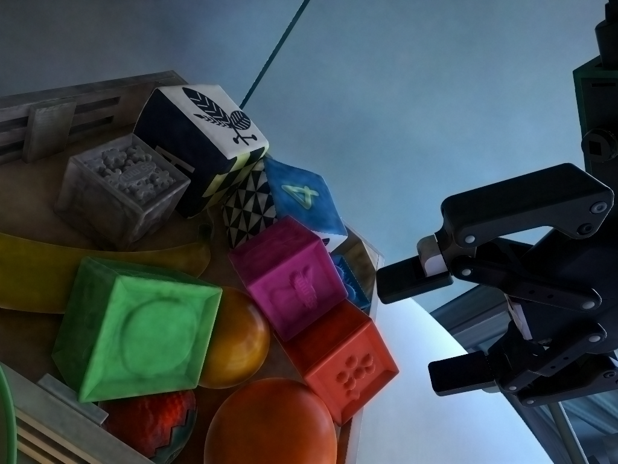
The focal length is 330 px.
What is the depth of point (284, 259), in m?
0.197
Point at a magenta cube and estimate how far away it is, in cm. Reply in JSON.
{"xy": [278, 253], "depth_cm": 21.1}
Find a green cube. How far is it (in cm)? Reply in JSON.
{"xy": [125, 315], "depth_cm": 14.6}
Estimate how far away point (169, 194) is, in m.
0.224
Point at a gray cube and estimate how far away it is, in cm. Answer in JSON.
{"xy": [139, 183], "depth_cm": 21.6}
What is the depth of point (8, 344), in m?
0.168
